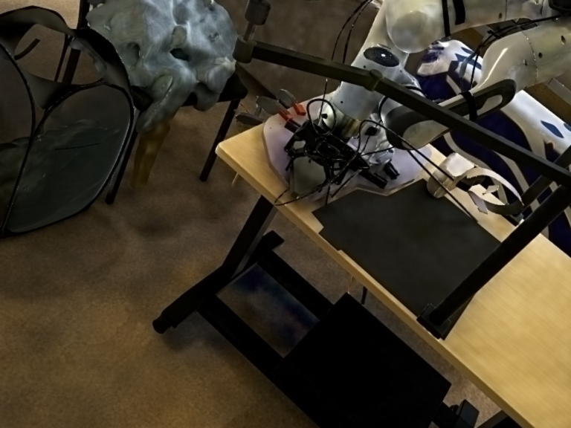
distance between the white rounded box at (450, 165) and the black furniture at (230, 92) (metres): 0.84
farther from viewpoint the white rounded box at (450, 165) vs the black furniture at (230, 92): black furniture
the spot at pixel (185, 331) distance from viewpoint (metres): 1.88
the spot at pixel (514, 179) depth (metres): 2.15
the spot at pixel (293, 160) depth from viewpoint (metres): 1.33
